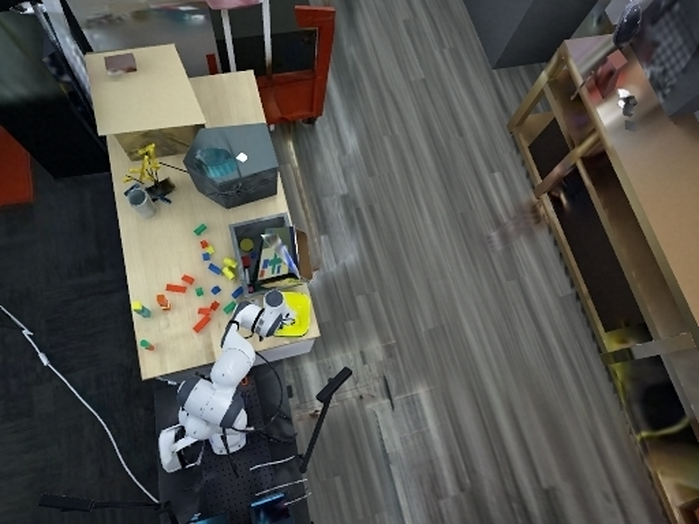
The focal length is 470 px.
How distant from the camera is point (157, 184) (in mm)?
2319

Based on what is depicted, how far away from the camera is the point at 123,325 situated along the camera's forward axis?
9.814 feet

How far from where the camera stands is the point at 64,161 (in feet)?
10.017

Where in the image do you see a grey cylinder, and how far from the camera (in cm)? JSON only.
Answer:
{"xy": [144, 206], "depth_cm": 220.4}

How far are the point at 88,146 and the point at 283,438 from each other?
2.171 m

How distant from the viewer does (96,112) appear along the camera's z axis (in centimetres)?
209.5

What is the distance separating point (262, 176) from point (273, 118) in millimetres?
1330

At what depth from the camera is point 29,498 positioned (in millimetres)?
2642

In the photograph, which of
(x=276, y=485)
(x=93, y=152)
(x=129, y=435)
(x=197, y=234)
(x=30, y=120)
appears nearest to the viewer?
(x=276, y=485)

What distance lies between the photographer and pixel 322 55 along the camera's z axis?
2.909 m

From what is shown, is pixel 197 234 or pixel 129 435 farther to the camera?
pixel 129 435

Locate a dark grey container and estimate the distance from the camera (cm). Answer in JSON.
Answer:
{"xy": [246, 149], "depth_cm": 216.6}

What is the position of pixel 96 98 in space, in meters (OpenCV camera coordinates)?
(-1.129, -0.727, 2.116)

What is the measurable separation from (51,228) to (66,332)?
713mm

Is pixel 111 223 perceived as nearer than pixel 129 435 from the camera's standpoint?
No

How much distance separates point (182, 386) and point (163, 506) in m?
0.625

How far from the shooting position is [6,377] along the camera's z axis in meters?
2.816

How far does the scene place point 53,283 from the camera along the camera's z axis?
3.018 meters

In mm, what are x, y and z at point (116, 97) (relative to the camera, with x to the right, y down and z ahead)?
(-1044, -738, 2130)
